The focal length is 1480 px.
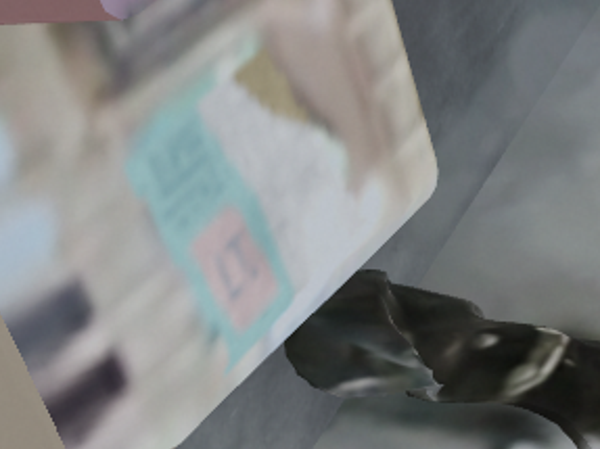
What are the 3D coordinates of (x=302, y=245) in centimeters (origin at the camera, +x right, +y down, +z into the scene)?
(0.1, 0.7, 51.6)

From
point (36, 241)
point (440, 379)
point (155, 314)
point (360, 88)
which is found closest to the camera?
point (36, 241)

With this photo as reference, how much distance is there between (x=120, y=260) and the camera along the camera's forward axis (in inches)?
17.74

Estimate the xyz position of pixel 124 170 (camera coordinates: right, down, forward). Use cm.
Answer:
(-5.3, -1.6, 44.7)

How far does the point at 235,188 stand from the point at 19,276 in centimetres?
8.7

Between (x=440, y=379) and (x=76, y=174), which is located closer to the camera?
(x=76, y=174)

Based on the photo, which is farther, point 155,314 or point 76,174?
point 155,314

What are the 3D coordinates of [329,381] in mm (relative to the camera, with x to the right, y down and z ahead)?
(12, 63, 591)

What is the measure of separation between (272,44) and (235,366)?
10.9 cm

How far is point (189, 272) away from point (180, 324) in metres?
0.02

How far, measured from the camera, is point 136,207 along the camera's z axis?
45.2 cm

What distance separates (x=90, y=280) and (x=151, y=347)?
1.33 inches

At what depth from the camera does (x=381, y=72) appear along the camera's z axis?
546mm

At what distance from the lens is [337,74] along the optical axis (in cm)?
52.6

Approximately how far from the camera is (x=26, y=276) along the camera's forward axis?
432 millimetres

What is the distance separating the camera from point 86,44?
17.03 inches

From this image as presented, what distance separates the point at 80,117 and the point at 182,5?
0.06m

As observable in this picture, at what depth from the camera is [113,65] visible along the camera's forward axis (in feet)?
1.45

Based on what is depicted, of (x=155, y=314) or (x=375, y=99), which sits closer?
(x=155, y=314)

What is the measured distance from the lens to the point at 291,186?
0.51 metres

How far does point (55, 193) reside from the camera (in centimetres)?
43.0

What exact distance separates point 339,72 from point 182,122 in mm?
82

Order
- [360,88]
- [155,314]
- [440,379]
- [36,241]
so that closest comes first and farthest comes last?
1. [36,241]
2. [155,314]
3. [360,88]
4. [440,379]
